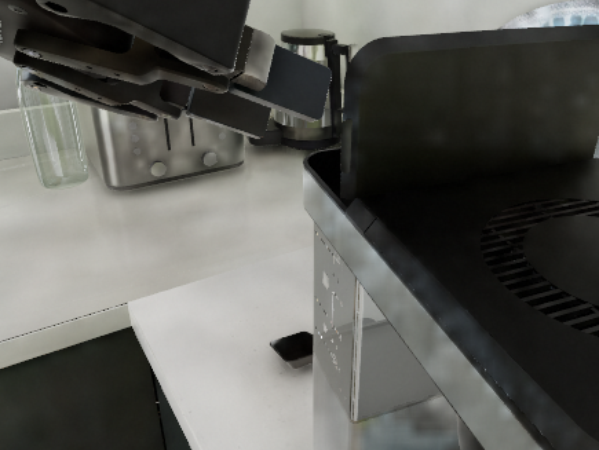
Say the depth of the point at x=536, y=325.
I'd estimate 19.4 cm.

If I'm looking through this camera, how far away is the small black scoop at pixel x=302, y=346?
68.6 cm from the camera.

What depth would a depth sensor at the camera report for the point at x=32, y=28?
About 18.0 cm from the camera.

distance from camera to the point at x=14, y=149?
Around 124.3 cm.

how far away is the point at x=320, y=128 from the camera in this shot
It's 123.2 cm away.

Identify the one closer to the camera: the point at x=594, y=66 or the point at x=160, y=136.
The nearer one is the point at x=594, y=66.

